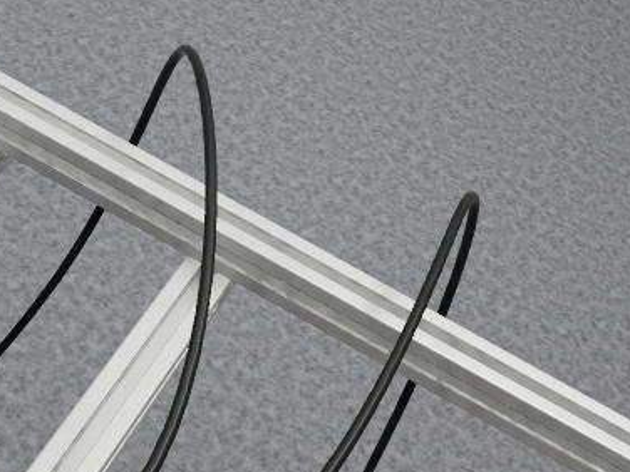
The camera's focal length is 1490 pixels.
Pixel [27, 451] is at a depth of 4.0 feet.
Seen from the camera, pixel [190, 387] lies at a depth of 1.4 feet.
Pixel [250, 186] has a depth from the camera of 5.1 feet.
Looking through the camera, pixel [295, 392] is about 4.5 feet away.
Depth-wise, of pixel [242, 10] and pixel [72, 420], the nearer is pixel [72, 420].
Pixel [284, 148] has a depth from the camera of 5.3 feet.
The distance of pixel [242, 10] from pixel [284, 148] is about 0.8 feet.
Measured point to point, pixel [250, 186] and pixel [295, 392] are 0.9 feet apart.
